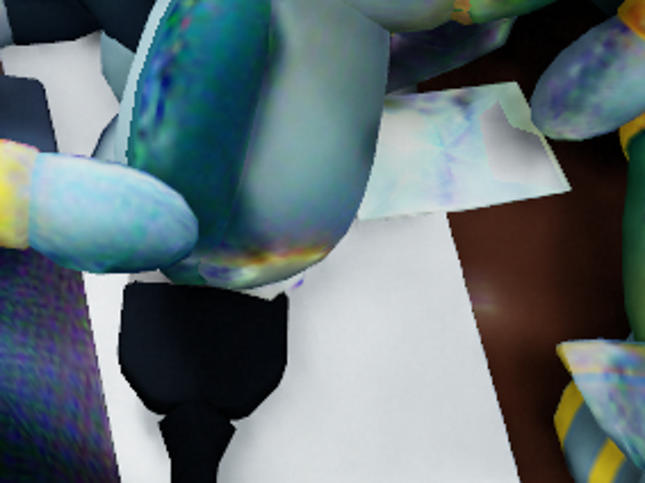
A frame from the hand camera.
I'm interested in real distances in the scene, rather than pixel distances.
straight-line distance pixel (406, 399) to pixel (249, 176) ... 87 mm.
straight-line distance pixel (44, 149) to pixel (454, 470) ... 151 mm.
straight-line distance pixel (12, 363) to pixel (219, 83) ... 104 mm.
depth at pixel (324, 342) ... 264 mm.
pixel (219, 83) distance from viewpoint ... 193 mm.
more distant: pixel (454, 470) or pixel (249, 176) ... Pixel (454, 470).
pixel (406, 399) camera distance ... 259 mm.
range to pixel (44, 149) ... 279 mm.
